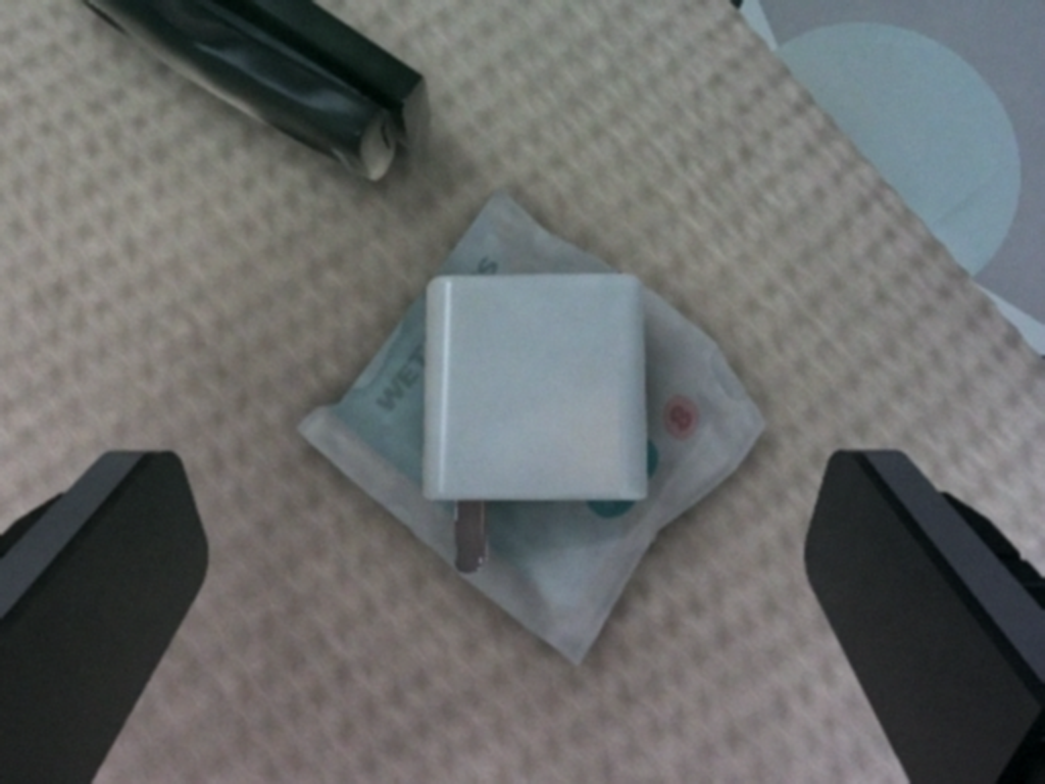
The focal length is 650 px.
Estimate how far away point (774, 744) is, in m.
0.177
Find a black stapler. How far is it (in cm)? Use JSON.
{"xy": [262, 47], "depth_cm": 16.4}
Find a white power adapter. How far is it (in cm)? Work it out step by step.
Pixel: (537, 393)
Edge pixels: (424, 423), (647, 423)
Size in pixels = 647 - 424 = 223 px
Actual size ≈ 5.0 cm
Distance from the camera = focal length · actual size / size in pixels = 650 · 5.0 / 223 = 14.6 cm
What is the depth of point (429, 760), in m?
0.176
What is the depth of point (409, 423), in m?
0.175
